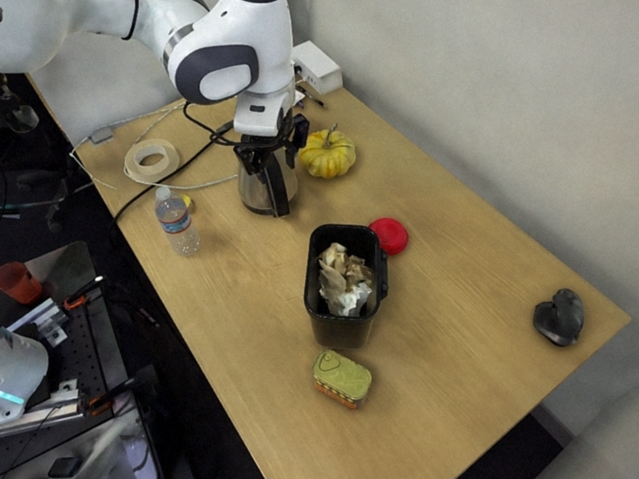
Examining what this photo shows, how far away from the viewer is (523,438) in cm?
158.1

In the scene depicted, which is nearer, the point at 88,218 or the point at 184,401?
the point at 184,401

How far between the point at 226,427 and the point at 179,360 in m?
0.32

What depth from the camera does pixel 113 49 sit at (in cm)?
115.3

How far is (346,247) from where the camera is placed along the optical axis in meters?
0.92

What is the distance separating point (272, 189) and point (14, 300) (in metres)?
0.65

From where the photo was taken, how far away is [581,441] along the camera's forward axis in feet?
3.06

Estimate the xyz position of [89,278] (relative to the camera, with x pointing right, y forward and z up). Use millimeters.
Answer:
(-534, 1054, -89)

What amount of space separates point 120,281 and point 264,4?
1.66m

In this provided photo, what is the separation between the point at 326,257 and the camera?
2.780ft

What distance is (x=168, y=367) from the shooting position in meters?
1.73

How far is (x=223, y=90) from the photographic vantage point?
596 mm

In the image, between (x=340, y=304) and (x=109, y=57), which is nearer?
(x=340, y=304)

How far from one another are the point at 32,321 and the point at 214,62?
707 millimetres

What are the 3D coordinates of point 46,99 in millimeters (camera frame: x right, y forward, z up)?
(-689, 1133, 353)

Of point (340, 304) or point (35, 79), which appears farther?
point (35, 79)

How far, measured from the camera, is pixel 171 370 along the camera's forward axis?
172.3cm
